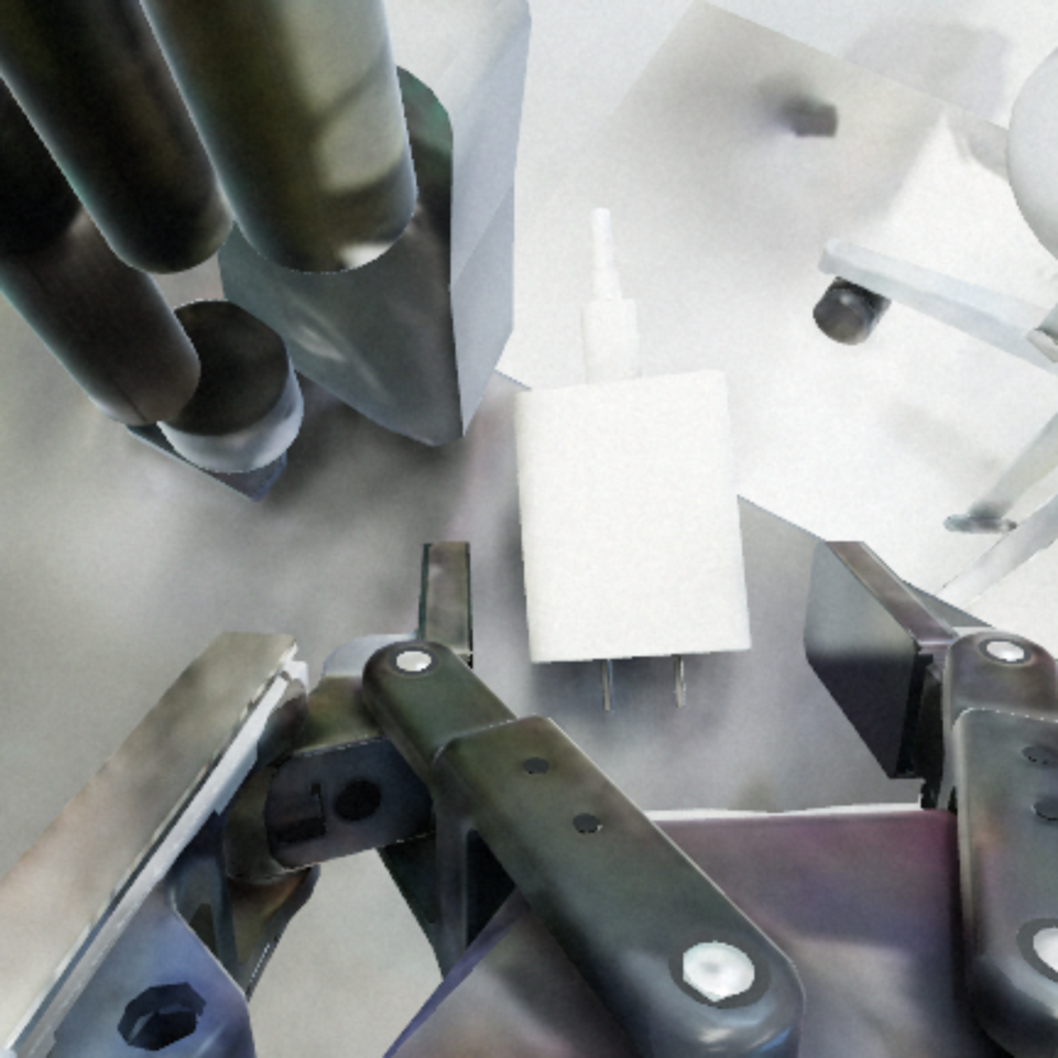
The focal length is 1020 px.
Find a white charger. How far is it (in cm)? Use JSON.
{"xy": [623, 525], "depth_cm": 17.4}
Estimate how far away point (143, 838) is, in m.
0.08
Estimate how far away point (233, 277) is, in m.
0.18
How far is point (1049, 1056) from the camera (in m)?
0.07
